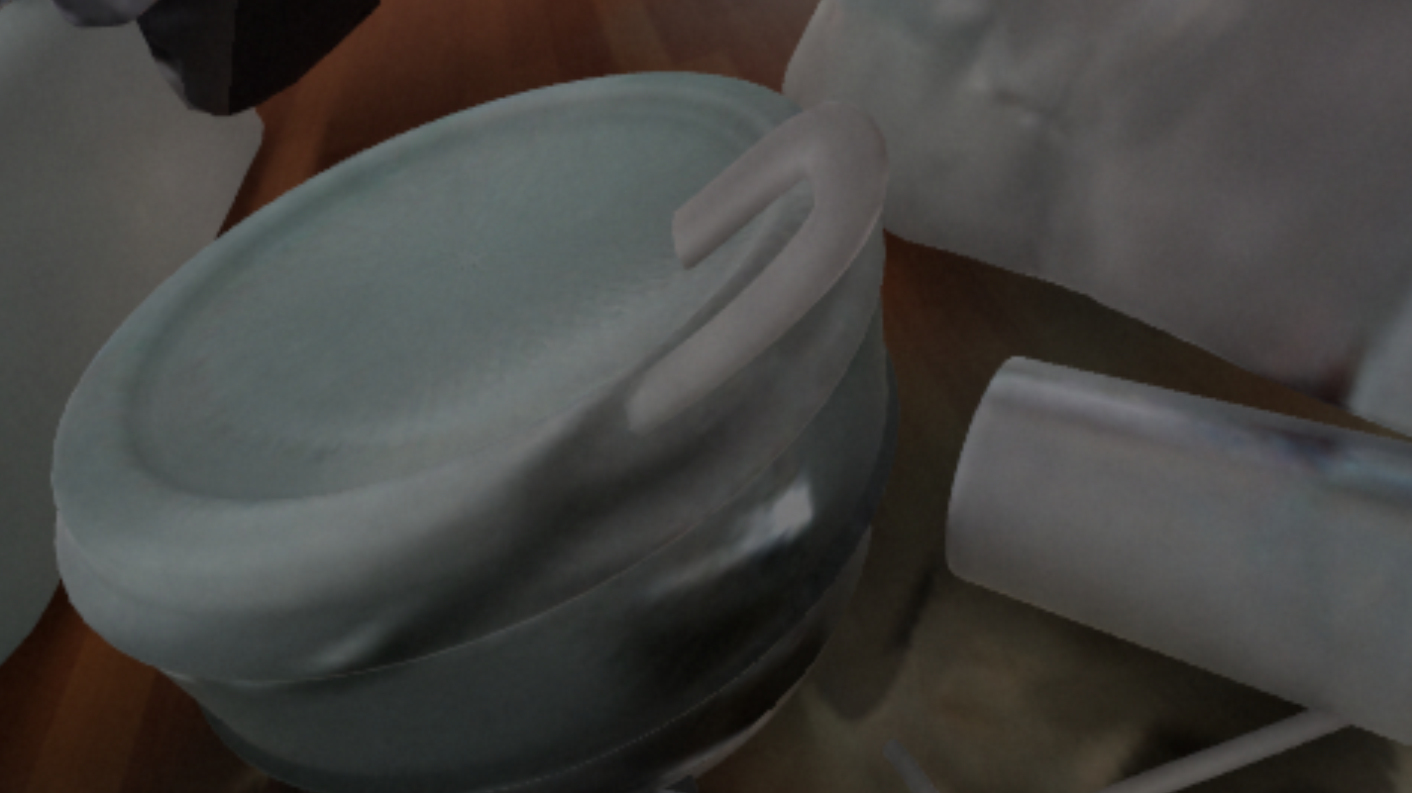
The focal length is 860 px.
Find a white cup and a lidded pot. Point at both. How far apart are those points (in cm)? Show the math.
White cup: at (1285, 550), depth: about 13.2 cm
Lidded pot: at (414, 749), depth: about 13.0 cm
Offset in the image plane: about 13.7 cm
Depth offset = 13.2 - 13.0 = 0.2 cm
Total distance = sqrt(offset in the image plane^2 + depth offset^2) = sqrt(13.7^2 + 0.2^2) = 13.7 cm
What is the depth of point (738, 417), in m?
0.12
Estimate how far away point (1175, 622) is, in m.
0.14
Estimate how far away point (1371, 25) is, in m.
0.14
